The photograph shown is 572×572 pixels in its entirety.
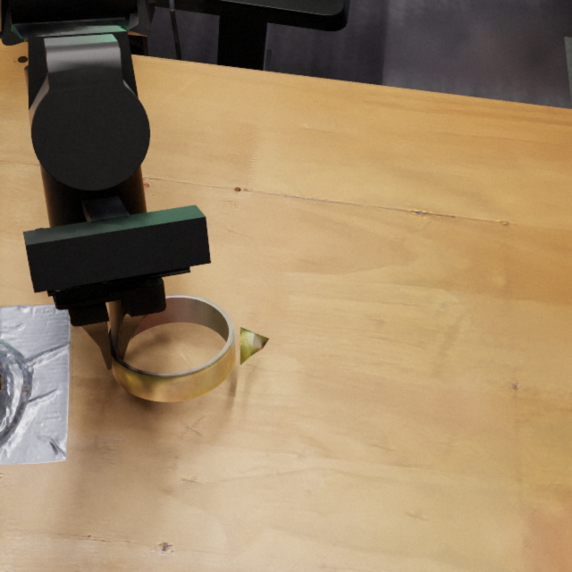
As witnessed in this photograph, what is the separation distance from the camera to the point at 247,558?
668 mm

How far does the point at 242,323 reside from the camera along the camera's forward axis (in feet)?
2.542

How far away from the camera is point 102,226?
54.9 cm

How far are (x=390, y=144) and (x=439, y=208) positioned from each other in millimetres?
77

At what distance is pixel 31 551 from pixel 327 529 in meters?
0.182

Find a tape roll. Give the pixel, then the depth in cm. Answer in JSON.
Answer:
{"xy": [196, 311], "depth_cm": 74.7}

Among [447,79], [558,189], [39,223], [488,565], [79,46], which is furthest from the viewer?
[447,79]

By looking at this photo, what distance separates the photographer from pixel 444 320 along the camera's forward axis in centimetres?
79.3

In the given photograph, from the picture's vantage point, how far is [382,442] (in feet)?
2.381

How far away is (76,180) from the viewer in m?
0.532

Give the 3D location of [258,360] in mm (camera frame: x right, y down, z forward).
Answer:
(-19, 52, 757)

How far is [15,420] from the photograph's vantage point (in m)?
0.708

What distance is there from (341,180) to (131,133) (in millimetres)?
359

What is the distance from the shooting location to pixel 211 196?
84.7 cm

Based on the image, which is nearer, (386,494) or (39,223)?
(386,494)

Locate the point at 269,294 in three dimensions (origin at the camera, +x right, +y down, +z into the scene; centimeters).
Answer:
(-1.2, 0.6, 79.3)

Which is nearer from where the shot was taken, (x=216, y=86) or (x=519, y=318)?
(x=519, y=318)

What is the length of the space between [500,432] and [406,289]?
13.2 cm
